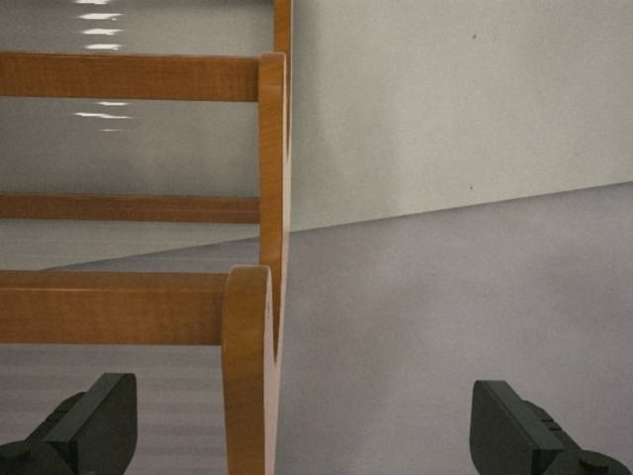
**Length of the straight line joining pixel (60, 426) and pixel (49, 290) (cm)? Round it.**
Roughly 5 centimeters.

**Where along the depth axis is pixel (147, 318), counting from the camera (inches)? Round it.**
Roughly 6 inches.

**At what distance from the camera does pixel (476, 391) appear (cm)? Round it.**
Roughly 14 centimeters.

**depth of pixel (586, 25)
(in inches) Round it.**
Roughly 16 inches.

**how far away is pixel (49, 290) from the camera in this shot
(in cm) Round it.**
Roughly 15 centimeters.

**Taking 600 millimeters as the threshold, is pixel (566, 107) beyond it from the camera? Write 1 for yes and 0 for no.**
0

